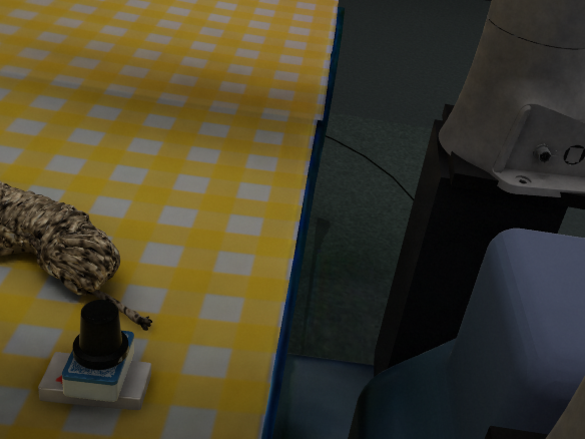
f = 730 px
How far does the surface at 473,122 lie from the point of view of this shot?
The camera is 743mm from the surface at 473,122.
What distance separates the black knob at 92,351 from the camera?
Roughly 427mm from the viewpoint.
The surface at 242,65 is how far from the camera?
907mm.
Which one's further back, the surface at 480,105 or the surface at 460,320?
The surface at 460,320 is more distant.
